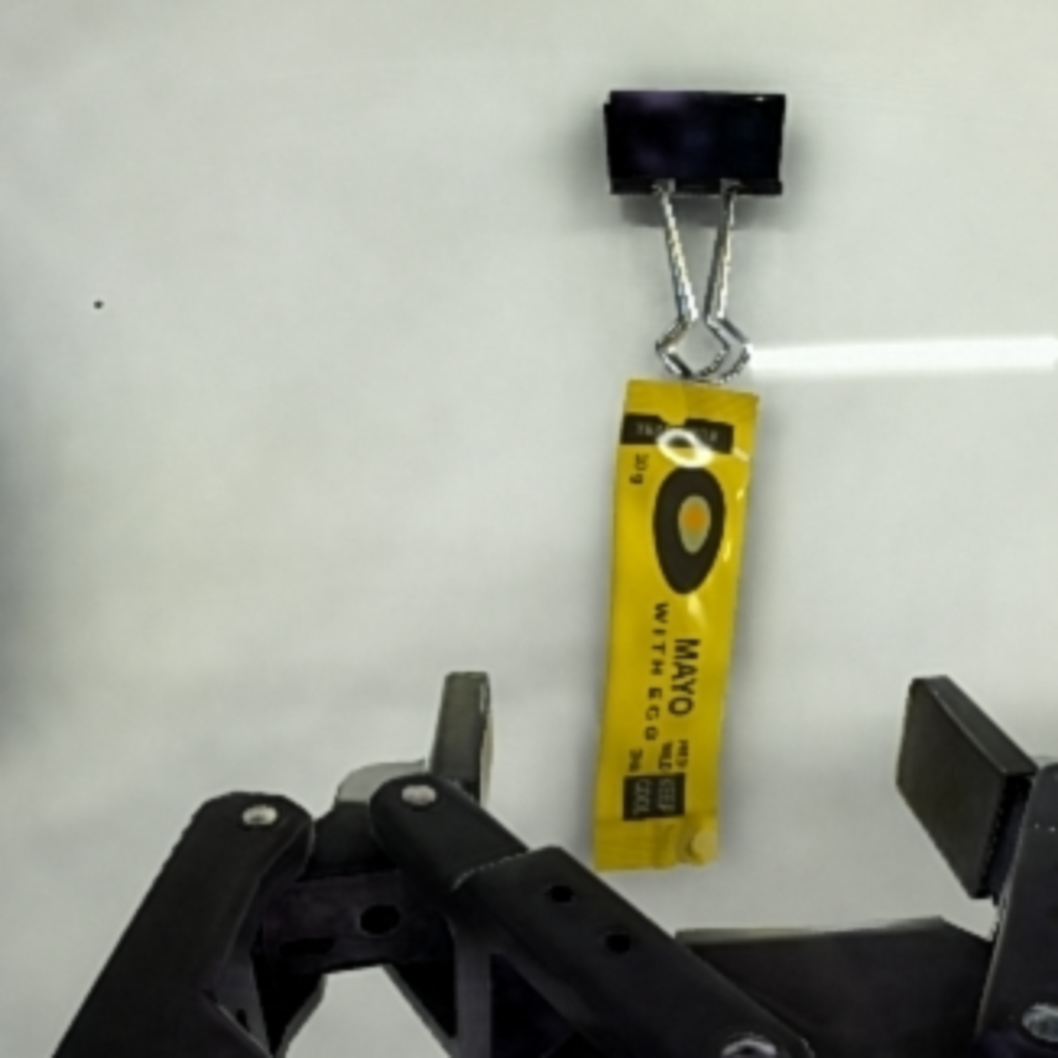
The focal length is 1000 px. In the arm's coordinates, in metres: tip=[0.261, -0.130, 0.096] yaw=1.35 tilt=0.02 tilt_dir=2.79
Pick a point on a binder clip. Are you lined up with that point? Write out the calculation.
Binder clip: pixel (686, 141)
Going straight down, the gripper lands at: (671, 638)
Error right in the picture ≈ -0.002 m
Error up in the picture ≈ 0.097 m
Picture right, in the arm's axes = (cos(yaw), sin(yaw)) = (cos(1.35), sin(1.35)) = (0.219, 0.976)
Picture up, in the arm's axes = (-sin(yaw), cos(yaw)) = (-0.976, 0.219)
Move = error right × picture right + error up × picture up = -0.002 × (0.219, 0.976) + 0.097 × (-0.976, 0.219) = (-0.095, 0.019) m
Goal = tip + move = (0.261, -0.130) + (-0.095, 0.019) = (0.166, -0.111) m
Length of the move = √((-0.095)² + 0.019²) = 0.097 m
Lined up (within 0.02 m)? 0.097 ≥ 0.02, so no
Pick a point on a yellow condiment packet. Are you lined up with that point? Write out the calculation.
Yellow condiment packet: pixel (683, 465)
Going straight down, the gripper lands at: (671, 638)
Error right in the picture ≈ 0.000 m
Error up in the picture ≈ 0.035 m
Picture right, in the arm's axes = (cos(yaw), sin(yaw)) = (cos(1.35), sin(1.35)) = (0.219, 0.976)
Picture up, in the arm's axes = (-sin(yaw), cos(yaw)) = (-0.976, 0.219)
Move = error right × picture right + error up × picture up = 0.000 × (0.219, 0.976) + 0.035 × (-0.976, 0.219) = (-0.034, 0.008) m
Goal = tip + move = (0.261, -0.130) + (-0.034, 0.008) = (0.227, -0.122) m
Length of the move = √((-0.034)² + 0.008²) = 0.035 m
Lined up (within 0.02 m)? 0.035 ≥ 0.02, so no
